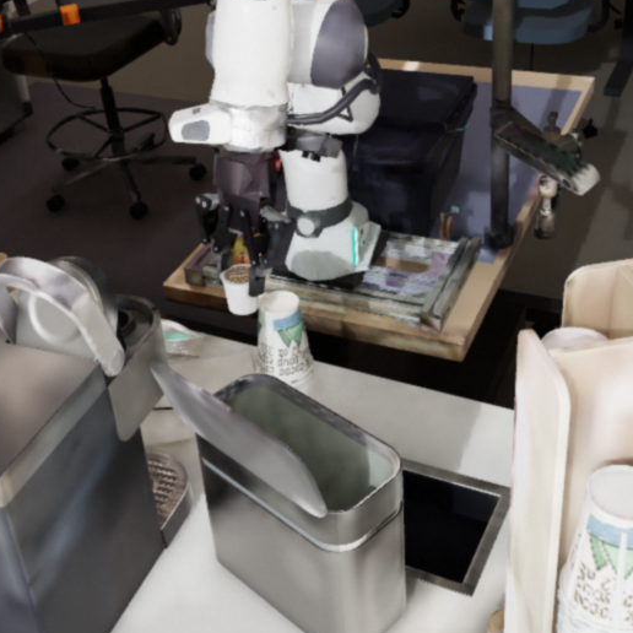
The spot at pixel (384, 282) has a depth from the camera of 1.88 meters.
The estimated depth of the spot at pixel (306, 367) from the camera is 1.52 meters.
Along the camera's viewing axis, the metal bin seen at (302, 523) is 1.04 meters out.
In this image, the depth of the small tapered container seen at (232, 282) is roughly 1.17 meters.
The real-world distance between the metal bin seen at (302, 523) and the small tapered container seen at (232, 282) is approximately 0.29 meters.
